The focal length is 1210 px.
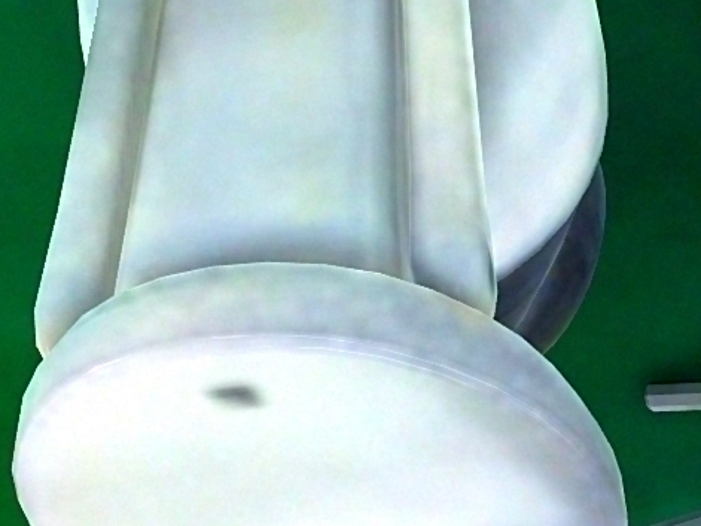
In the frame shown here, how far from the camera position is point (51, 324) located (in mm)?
134

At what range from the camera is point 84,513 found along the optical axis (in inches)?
5.76

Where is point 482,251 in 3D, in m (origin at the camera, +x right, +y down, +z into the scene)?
(0.014, -0.001, 0.127)

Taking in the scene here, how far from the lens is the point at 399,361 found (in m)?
0.116

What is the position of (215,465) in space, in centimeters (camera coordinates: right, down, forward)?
(-1.5, 2.2, 13.6)

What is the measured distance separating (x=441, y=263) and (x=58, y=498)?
0.173ft

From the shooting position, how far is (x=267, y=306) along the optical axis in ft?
0.372

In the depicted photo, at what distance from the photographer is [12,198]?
31.2 cm

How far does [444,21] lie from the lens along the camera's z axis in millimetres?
145

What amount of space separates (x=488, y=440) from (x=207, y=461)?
31 mm

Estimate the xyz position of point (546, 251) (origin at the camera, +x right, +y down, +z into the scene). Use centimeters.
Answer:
(3.5, -0.2, 21.3)

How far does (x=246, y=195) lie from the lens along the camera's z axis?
0.440ft

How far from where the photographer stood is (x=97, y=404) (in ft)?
0.406

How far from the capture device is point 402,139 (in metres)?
0.145
